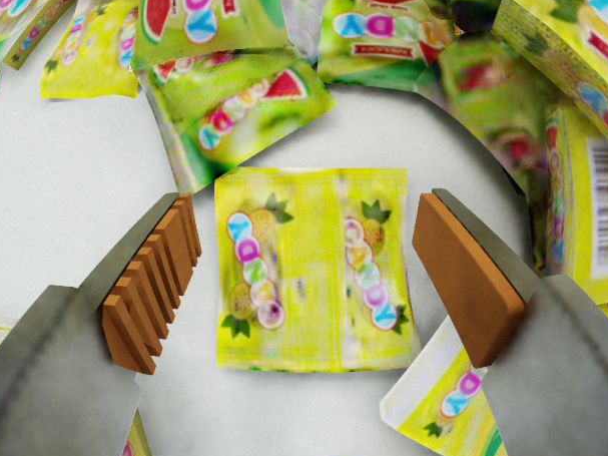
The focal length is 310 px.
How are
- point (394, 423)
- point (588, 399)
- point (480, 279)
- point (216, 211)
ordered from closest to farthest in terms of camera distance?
point (588, 399)
point (480, 279)
point (394, 423)
point (216, 211)

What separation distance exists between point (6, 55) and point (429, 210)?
197 mm

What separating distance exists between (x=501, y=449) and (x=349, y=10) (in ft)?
0.527

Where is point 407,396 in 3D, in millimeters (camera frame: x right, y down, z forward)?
(27, 44, 69)

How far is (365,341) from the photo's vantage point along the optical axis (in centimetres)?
8.3

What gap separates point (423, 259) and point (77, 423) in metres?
0.070

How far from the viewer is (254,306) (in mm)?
85

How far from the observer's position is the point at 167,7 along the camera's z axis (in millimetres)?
82

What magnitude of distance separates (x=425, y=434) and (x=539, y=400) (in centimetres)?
5.3

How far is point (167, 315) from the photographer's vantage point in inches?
2.01

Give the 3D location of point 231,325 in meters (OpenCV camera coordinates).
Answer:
(-0.021, 0.029, 0.086)

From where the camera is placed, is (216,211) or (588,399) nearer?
(588,399)

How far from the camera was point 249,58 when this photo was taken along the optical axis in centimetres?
8.7

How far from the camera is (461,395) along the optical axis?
6.9 cm

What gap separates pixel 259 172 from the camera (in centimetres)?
9.2

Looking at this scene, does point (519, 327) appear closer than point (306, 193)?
Yes

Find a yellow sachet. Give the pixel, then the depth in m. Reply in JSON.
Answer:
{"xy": [278, 243], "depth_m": 0.085}

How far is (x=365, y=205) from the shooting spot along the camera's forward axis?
0.089 metres
